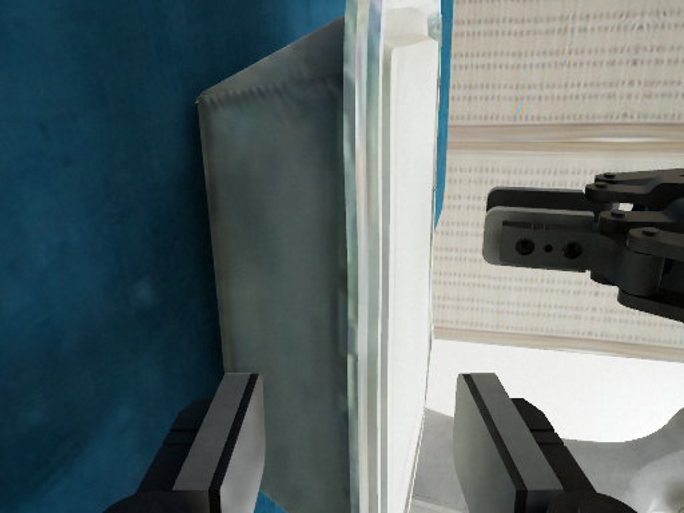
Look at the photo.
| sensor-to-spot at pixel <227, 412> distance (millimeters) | 96 |
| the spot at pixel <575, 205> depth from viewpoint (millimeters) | 229 |
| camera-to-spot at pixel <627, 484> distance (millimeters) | 545 |
